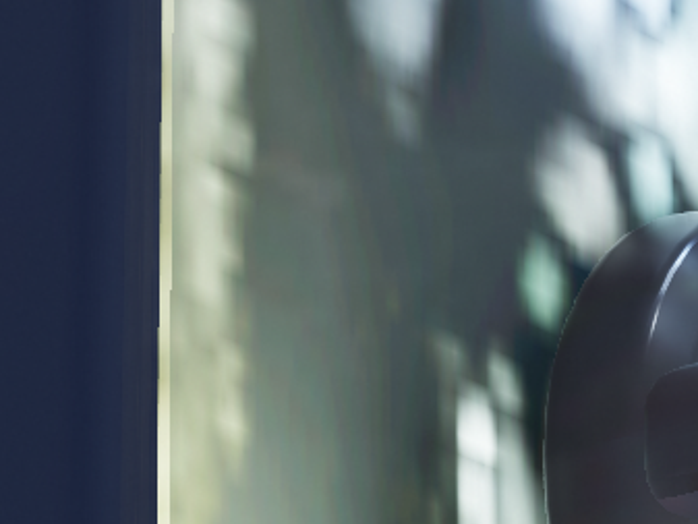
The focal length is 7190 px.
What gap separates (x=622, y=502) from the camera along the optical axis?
49.6cm

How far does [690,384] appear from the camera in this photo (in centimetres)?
49.5

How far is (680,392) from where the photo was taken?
0.496 meters

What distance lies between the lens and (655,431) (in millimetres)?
496

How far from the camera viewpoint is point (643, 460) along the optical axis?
0.497 m

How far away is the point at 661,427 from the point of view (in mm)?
496

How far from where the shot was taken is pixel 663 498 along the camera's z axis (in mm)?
495

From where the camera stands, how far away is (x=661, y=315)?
502 mm
